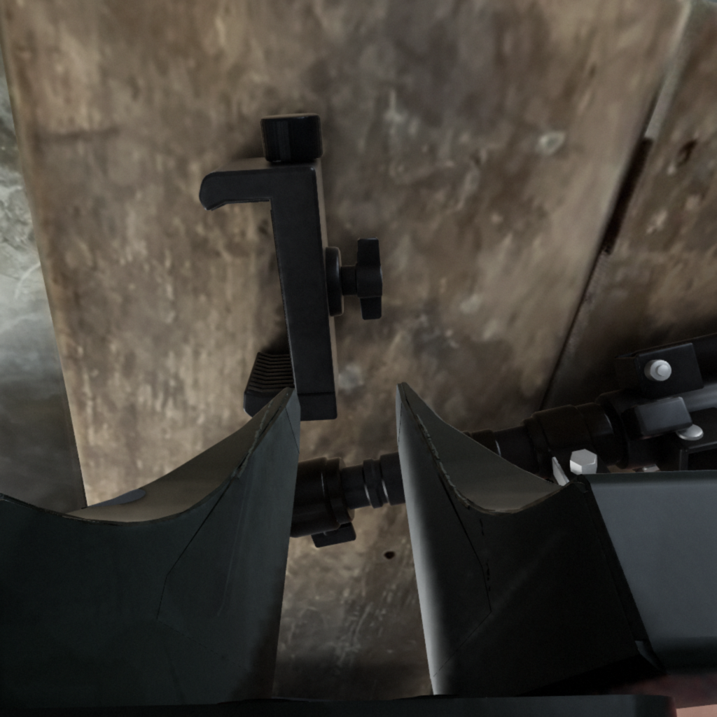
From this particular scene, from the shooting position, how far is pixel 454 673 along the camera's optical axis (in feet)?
0.256

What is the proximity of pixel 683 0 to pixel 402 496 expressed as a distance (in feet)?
0.590

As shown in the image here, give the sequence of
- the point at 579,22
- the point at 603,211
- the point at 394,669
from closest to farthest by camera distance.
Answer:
the point at 579,22 → the point at 603,211 → the point at 394,669

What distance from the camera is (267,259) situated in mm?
178

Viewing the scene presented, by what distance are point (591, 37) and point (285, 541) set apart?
0.550 ft

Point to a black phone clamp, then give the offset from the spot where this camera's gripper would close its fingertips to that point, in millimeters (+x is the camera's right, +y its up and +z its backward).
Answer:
(235, 183), offset (-30, 54, 3)

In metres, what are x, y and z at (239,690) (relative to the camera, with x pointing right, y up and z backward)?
(-0.020, -0.056, -0.085)

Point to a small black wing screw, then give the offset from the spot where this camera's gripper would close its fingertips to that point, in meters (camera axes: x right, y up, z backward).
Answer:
(365,276), offset (0.006, 0.032, -0.021)

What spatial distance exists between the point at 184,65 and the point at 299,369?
9.7 centimetres

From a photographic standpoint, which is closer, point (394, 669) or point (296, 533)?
point (296, 533)

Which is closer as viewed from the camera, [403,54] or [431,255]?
[403,54]

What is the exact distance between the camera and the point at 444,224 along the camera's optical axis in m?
0.175

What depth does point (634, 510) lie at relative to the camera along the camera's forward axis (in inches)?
1.13

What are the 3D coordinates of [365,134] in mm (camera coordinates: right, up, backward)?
(2, 71, -159)

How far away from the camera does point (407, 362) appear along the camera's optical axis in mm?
201

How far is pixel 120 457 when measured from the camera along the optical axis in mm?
222

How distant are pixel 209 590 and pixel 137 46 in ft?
0.493

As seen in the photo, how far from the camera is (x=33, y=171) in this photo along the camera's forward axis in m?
0.162

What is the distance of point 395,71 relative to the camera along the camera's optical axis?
151 mm
